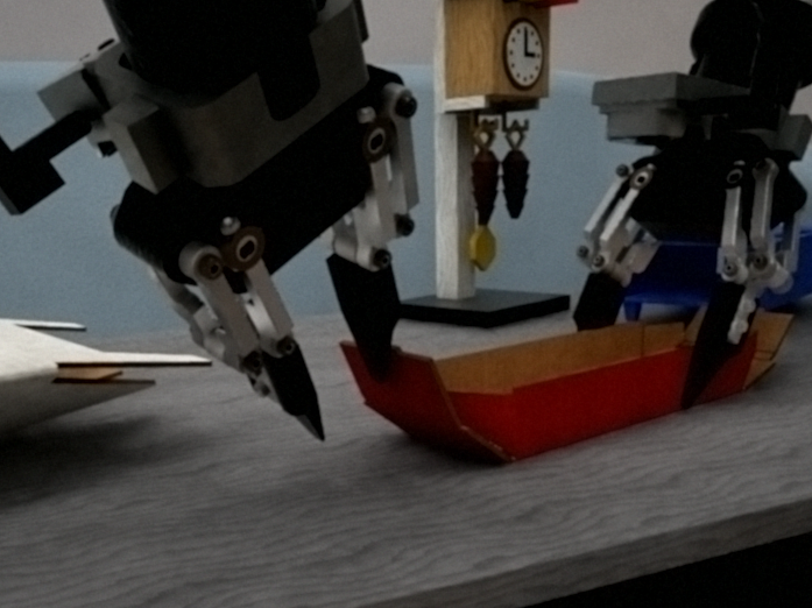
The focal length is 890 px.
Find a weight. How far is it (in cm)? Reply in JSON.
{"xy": [481, 186], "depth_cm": 65.7}
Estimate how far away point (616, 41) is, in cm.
119.2
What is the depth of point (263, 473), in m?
0.347
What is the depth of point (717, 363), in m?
0.414
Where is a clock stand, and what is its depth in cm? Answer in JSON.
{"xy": [446, 303], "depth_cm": 69.4}
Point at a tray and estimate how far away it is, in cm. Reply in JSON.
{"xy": [580, 372], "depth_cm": 36.3}
